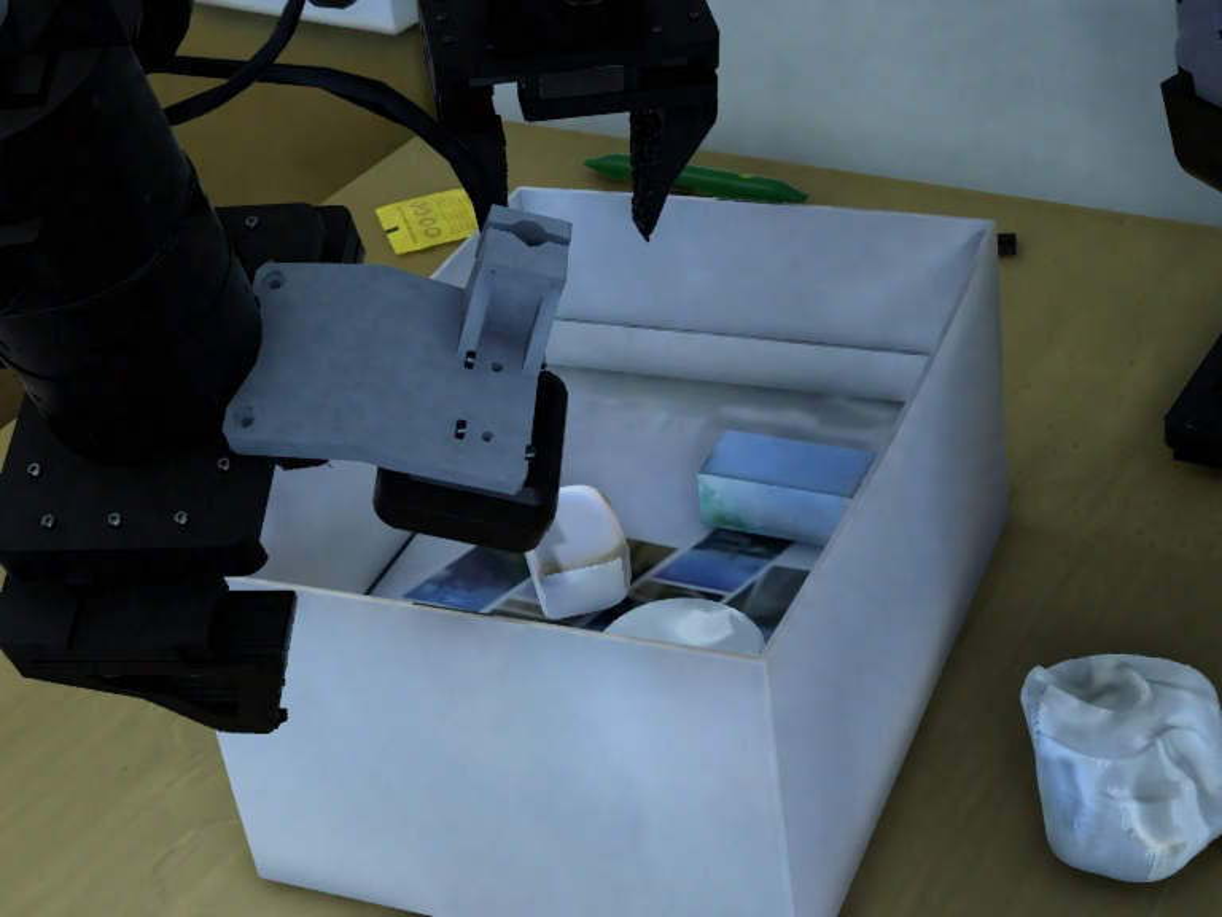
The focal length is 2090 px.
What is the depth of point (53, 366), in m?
0.454
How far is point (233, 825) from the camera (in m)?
0.822
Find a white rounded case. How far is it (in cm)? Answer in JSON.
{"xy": [565, 558], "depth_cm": 80.7}
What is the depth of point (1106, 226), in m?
1.133
